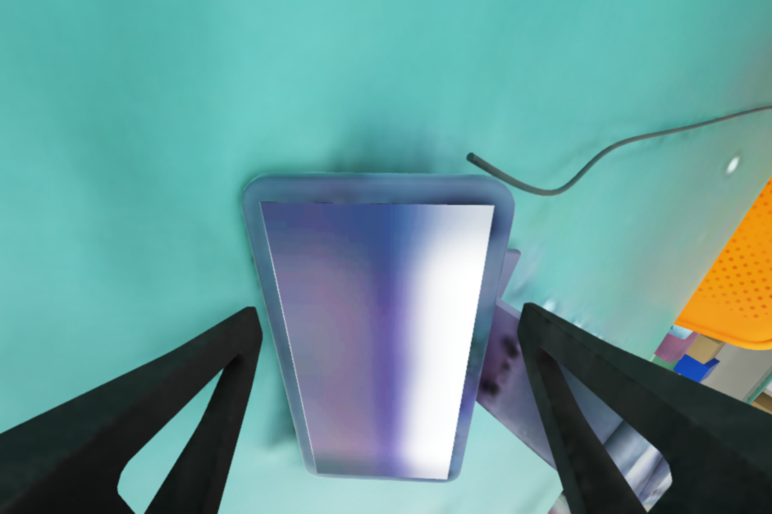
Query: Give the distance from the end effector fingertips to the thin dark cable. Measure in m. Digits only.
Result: 0.061
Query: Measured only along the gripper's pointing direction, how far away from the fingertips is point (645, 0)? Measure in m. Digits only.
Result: 0.103
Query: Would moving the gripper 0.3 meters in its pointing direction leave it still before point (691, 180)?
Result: no
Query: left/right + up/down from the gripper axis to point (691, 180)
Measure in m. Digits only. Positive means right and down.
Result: +0.244, +0.013
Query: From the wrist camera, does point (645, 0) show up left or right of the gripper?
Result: right
